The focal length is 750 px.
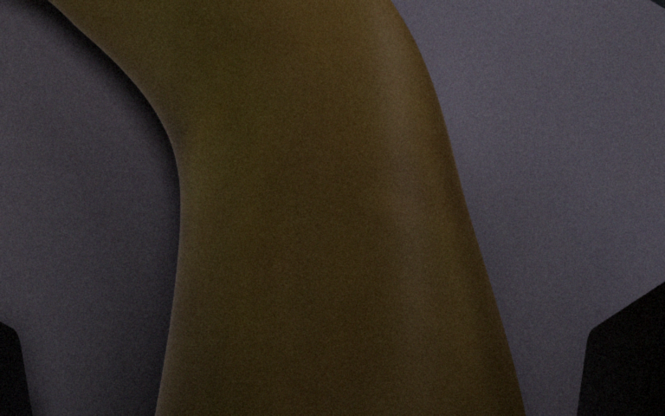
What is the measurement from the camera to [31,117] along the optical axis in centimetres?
11.8

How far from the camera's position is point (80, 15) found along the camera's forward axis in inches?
4.72

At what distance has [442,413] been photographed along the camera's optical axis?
65 millimetres

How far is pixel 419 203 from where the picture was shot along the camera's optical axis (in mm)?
81

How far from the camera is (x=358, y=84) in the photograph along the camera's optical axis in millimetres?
91

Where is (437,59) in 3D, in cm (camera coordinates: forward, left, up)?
(16.5, -2.3, 3.3)

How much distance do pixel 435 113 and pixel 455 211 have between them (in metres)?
0.015

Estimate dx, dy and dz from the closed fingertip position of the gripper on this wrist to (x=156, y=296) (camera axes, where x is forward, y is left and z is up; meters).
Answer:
(0.028, 0.022, 0.005)

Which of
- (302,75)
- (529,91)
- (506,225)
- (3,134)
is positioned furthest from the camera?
(529,91)

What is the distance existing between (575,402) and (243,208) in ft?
0.221

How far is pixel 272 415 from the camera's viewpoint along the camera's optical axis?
6.5 cm

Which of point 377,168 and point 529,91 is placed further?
point 529,91

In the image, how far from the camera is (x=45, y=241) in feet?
0.347

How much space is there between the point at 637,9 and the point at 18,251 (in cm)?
18.0

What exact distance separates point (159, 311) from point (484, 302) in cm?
4.9

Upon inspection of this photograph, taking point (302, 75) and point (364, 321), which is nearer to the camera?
point (364, 321)

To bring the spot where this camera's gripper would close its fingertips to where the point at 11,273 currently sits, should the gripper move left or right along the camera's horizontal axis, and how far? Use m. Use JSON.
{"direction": "left", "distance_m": 0.040}

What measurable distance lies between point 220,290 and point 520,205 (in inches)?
3.20

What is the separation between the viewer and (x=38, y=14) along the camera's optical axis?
0.133 meters

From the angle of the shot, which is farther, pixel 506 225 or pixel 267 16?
pixel 506 225

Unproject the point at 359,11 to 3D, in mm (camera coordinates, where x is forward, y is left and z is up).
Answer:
(98, -4, 26)

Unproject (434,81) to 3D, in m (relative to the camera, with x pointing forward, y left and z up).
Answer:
(0.159, -0.022, 0.027)

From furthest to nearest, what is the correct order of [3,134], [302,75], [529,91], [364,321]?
1. [529,91]
2. [3,134]
3. [302,75]
4. [364,321]

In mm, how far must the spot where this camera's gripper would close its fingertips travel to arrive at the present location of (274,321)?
10

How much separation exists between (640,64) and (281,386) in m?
0.161

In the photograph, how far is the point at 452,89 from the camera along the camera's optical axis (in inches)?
6.29
